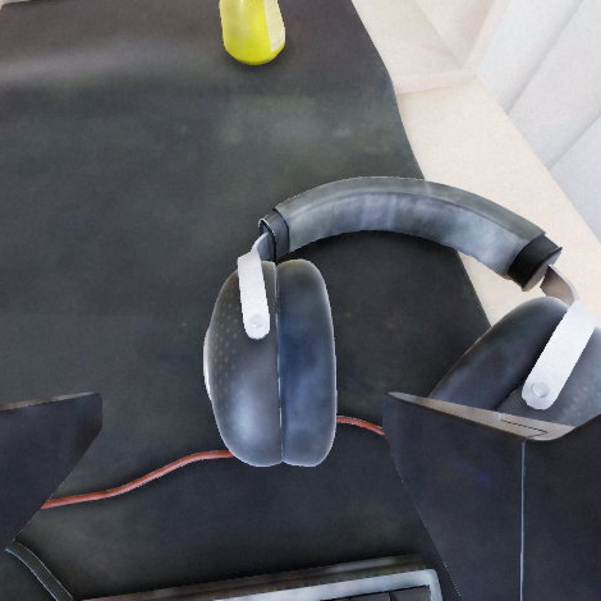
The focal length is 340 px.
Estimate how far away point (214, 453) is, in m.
0.188
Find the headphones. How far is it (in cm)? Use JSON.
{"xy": [547, 356], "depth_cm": 13.2}
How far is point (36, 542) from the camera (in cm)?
19.1
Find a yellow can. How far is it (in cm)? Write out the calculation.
Pixel: (262, 33)
Opposite edges: (222, 26), (283, 26)
Span in the image = 283 - 222 = 61 px
True span ≈ 5.9 cm
Depth = focal length × true span / span in the image = 340 × 5.9 / 61 = 32.9 cm
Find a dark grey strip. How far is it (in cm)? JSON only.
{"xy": [22, 555], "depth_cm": 18.0}
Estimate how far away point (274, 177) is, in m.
0.302
